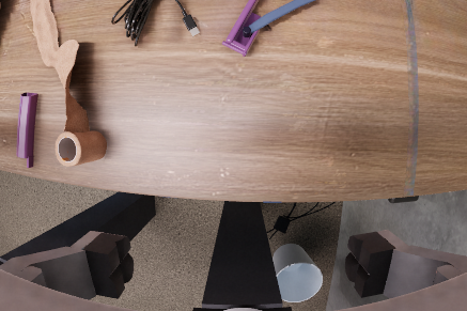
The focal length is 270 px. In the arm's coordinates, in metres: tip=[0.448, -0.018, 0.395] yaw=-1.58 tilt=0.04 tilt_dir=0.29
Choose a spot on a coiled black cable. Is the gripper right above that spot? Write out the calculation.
Coiled black cable: pixel (136, 6)
Spot straight below the gripper: (241, 155)
Offset right in the image ≈ -0.165 m
Offset up in the image ≈ 0.228 m
Image right, in the arm's axes = (cos(yaw), sin(yaw)) = (cos(-1.58), sin(-1.58)) = (-0.009, -1.000)
Image up, in the arm's axes = (-sin(yaw), cos(yaw)) = (1.000, -0.009)
Move = offset right * image right + offset up * image up = -0.165 * (-0.009, -1.000) + 0.228 * (1.000, -0.009) = (0.229, 0.163) m
Goal = tip + move = (0.448, -0.018) + (0.229, 0.163) = (0.677, 0.145) m
Distance to move = sqrt(0.229^2 + 0.163^2) = 0.281 m
Lined up (within 0.02 m)? 0.281 >= 0.02, so no
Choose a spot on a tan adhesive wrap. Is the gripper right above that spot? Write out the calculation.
Tan adhesive wrap: pixel (68, 149)
Spot straight below the gripper: (241, 155)
Offset right in the image ≈ -0.251 m
Offset up in the image ≈ 0.009 m
Image right, in the arm's axes = (cos(yaw), sin(yaw)) = (cos(-1.58), sin(-1.58)) = (-0.009, -1.000)
Image up, in the arm's axes = (-sin(yaw), cos(yaw)) = (1.000, -0.009)
Move = offset right * image right + offset up * image up = -0.251 * (-0.009, -1.000) + 0.009 * (1.000, -0.009) = (0.011, 0.251) m
Goal = tip + move = (0.448, -0.018) + (0.011, 0.251) = (0.459, 0.233) m
Distance to move = sqrt(0.011^2 + 0.251^2) = 0.251 m
Lined up (within 0.02 m)? 0.251 >= 0.02, so no
